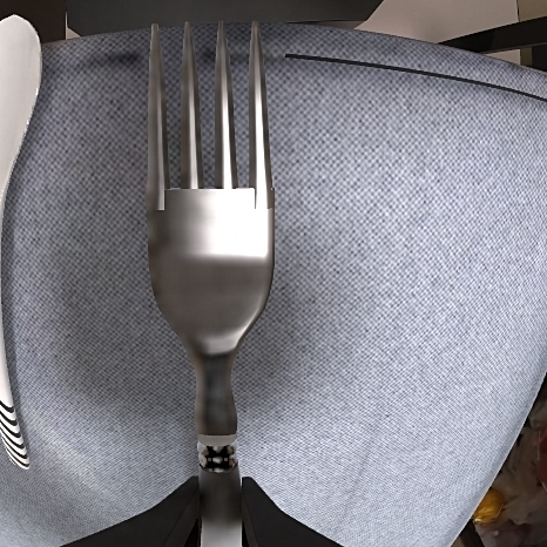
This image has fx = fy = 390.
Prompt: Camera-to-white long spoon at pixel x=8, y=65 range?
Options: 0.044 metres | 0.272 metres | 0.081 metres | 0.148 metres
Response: 0.081 metres

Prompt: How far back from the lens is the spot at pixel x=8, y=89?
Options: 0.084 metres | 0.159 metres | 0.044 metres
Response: 0.084 metres

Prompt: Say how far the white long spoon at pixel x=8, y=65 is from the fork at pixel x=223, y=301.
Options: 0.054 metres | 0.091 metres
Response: 0.091 metres

